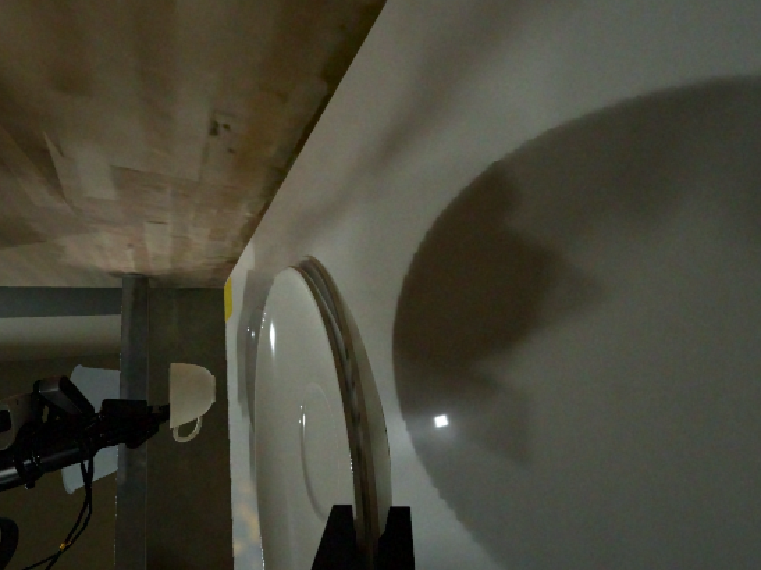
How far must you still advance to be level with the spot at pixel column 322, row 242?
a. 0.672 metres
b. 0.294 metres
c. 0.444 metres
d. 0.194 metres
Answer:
d. 0.194 metres
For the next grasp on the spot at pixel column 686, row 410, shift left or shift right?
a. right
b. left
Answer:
a. right
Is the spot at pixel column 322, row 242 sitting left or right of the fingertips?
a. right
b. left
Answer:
b. left
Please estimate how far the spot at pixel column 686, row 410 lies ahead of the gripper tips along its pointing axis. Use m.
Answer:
0.006 metres.
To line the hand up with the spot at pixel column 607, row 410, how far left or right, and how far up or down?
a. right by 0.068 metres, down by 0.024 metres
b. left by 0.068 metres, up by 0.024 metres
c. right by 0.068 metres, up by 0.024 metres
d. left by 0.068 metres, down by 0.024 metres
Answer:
c. right by 0.068 metres, up by 0.024 metres
